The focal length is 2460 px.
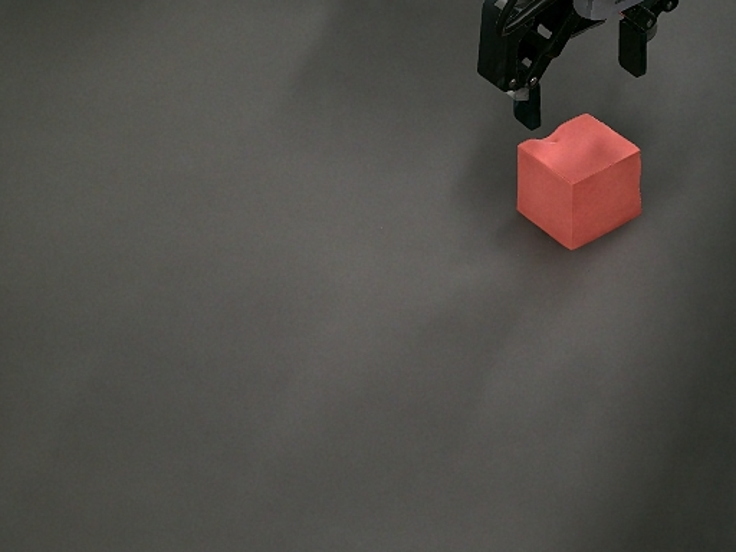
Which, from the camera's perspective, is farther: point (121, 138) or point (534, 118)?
point (121, 138)

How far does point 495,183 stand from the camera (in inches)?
69.21

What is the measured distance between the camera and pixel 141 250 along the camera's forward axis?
1.725 metres

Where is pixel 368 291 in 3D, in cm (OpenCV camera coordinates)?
(0.0, 1.0, 167.6)

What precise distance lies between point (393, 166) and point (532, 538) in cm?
38.4

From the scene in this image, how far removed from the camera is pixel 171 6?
1.957 m

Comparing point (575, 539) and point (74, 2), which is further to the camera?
point (74, 2)

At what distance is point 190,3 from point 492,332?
46.8 centimetres

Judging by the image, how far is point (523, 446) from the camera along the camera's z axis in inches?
61.10

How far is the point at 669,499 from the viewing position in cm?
150.9

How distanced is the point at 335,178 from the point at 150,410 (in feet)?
0.862

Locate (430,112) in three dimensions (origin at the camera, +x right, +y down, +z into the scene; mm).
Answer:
(46, -121, 1827)

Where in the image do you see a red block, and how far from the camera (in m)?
(581, 181), 1.666 m

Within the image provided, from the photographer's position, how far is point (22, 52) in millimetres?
1921

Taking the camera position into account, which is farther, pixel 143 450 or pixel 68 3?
pixel 68 3

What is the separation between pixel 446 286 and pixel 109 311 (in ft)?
0.753

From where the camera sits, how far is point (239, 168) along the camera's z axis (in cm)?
179.0

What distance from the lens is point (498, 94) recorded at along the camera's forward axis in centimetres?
184.0
